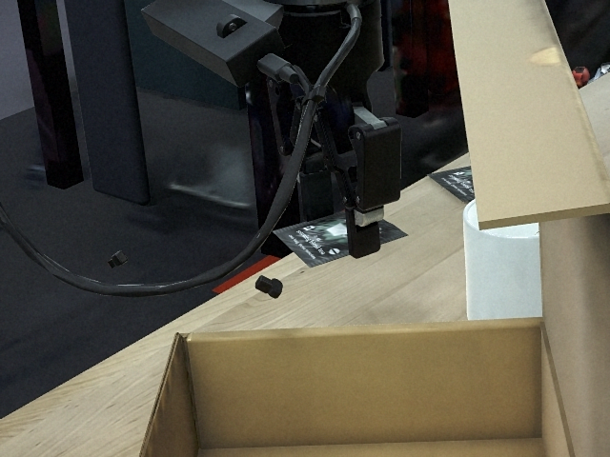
<question>Report the depth value at the spot at pixel (347, 369). Reply in plain English.</question>
<answer>790 mm.</answer>
<question>Which lies at the greater depth: the spot at pixel (12, 368) or the spot at pixel (214, 320)? Reply in plain English.</question>
<answer>The more distant is the spot at pixel (12, 368).</answer>
<question>In terms of depth, which comes first from the camera: the spot at pixel (487, 16) or the spot at pixel (457, 255)? Reply in plain English.</question>
<answer>The spot at pixel (487, 16) is closer to the camera.</answer>
<question>How much distance separates the camera from the spot at pixel (497, 253)? Reply in plain English.</question>
<answer>Estimated at 864 mm.</answer>
<question>I want to know how far the spot at pixel (272, 146) is from the camera. Reply in plain English.</question>
<answer>2928 mm or so.</answer>
<question>Distance, the spot at pixel (347, 369) to the spot at pixel (497, 253)? Reply in plain English.</question>
<answer>Close to 139 mm.</answer>
